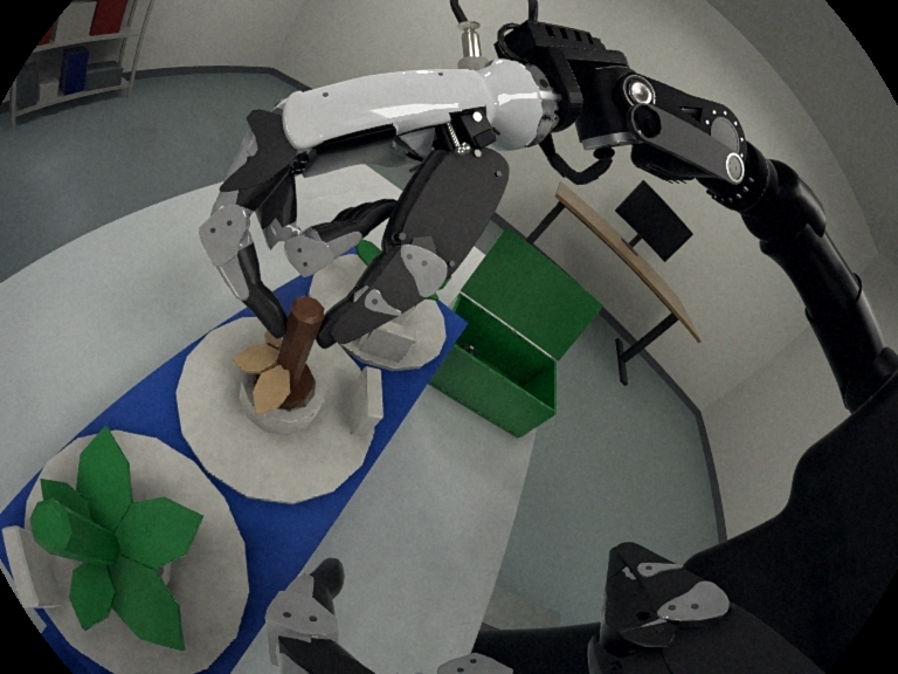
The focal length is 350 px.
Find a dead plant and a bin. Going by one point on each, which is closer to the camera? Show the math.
Dead plant: pixel (289, 365), depth ~ 12.8 cm
Bin: pixel (548, 295), depth ~ 42.8 cm
Comparison: 12.8 < 42.8
Closer: dead plant
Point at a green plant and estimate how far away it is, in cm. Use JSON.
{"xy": [106, 521], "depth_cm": 6.1}
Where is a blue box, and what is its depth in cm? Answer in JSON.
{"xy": [283, 538], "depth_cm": 12.0}
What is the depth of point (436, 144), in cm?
17.0
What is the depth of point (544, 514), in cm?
131.6
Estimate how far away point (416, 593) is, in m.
0.241
